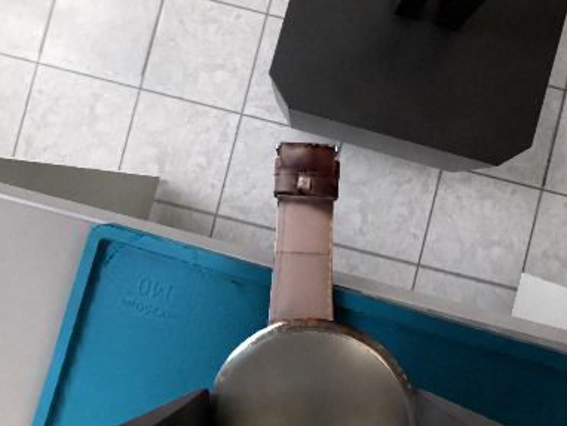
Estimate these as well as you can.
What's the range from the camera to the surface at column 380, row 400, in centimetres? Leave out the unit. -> 7.0
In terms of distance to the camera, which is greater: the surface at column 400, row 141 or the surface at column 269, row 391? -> surface at column 400, row 141
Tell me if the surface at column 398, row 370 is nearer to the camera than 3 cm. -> No.
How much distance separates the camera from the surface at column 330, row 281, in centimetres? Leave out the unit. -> 11.2
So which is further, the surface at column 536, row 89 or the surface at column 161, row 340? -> surface at column 536, row 89
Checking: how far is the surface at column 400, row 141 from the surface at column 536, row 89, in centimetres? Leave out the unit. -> 31.9
